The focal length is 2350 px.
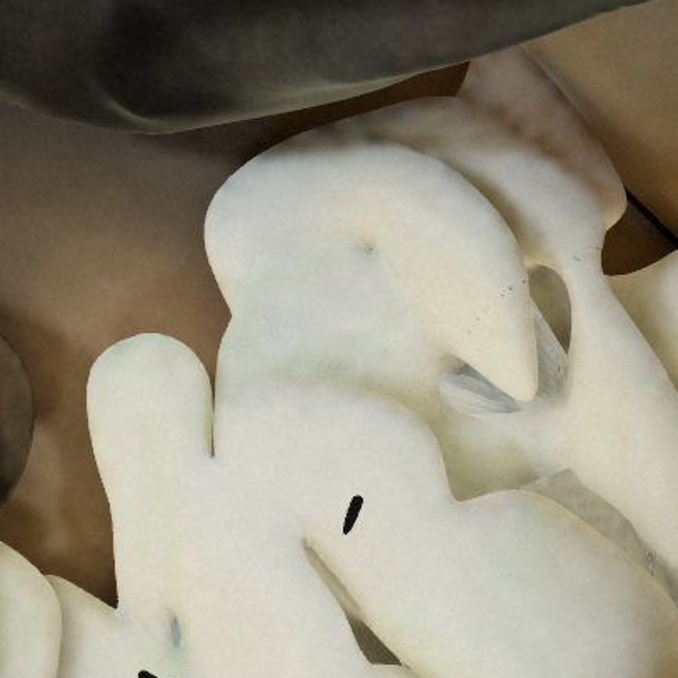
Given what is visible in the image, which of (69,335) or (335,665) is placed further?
(69,335)

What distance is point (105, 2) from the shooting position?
2.342 feet

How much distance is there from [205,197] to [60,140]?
0.183ft

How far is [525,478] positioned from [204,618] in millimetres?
113

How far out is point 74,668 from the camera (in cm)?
73.4

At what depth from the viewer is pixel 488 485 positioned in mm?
756

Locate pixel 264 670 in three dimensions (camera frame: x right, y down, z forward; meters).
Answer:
(-0.023, 0.100, 0.711)

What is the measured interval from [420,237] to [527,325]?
0.155 feet

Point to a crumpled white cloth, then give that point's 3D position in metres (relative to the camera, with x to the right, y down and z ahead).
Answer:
[252,538], at (-0.026, 0.061, 0.720)

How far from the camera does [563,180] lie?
0.775 meters

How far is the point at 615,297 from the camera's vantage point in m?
0.787

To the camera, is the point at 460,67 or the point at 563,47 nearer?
the point at 563,47

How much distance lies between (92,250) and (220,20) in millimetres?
151

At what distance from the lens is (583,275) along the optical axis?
0.754 meters

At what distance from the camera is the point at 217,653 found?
0.725 meters

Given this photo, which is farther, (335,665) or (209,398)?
(209,398)

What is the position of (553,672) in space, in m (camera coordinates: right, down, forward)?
(0.062, 0.097, 0.684)

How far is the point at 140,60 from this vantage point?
72.2cm
